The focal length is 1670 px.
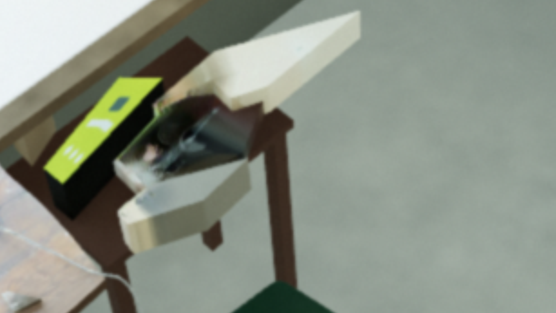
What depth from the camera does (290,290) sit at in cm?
279.6

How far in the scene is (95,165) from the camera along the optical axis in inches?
105.65

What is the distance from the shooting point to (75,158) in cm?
265.0

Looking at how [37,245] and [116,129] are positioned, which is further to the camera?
[116,129]

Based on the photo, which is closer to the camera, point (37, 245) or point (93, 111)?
point (37, 245)

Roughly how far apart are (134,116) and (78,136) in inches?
4.01

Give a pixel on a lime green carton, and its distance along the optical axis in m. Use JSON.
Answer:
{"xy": [71, 176], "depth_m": 2.635}

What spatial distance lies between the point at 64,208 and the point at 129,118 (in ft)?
0.59

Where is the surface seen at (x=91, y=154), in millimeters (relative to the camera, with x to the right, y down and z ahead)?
(-295, -3, 2657)

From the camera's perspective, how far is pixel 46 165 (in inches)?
104.09

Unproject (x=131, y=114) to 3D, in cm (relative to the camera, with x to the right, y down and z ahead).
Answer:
(-23.6, -6.7, 270.7)

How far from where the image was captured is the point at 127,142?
2.74 metres

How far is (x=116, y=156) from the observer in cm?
273.1

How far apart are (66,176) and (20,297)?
0.811ft

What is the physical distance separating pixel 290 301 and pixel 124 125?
0.40 m

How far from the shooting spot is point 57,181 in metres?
2.64

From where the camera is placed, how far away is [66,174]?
2.63m
